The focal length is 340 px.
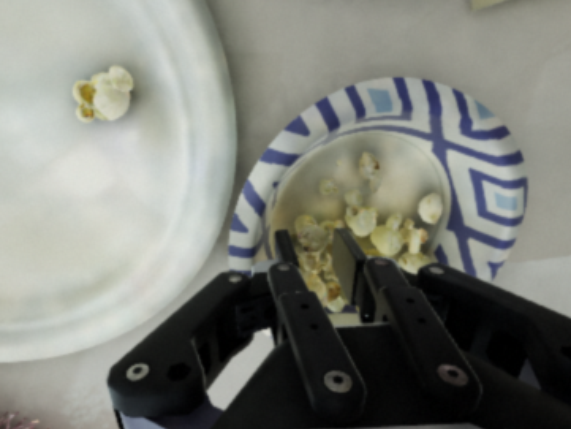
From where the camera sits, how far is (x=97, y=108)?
139 millimetres

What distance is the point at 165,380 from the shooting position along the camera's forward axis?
0.075 m

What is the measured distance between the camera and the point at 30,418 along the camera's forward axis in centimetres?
19.6

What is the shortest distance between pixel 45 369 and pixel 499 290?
9.27 inches

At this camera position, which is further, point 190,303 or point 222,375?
point 222,375

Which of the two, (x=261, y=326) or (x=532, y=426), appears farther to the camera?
(x=261, y=326)

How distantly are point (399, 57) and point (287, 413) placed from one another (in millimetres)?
169

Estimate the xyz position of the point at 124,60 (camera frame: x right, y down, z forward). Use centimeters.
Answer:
(-7.0, -6.5, 14.7)

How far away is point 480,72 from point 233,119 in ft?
0.436

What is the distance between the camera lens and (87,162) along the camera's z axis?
0.510 feet

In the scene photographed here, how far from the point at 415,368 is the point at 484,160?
0.410 ft

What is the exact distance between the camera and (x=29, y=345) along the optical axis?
0.158m

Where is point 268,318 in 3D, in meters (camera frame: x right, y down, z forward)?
(-0.007, 0.039, 0.122)

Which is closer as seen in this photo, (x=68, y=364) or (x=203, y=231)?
(x=203, y=231)

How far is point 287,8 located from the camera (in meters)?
0.158

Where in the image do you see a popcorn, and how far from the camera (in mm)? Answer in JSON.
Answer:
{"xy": [103, 105], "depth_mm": 139}

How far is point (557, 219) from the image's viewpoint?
0.243 m

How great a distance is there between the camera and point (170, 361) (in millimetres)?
80
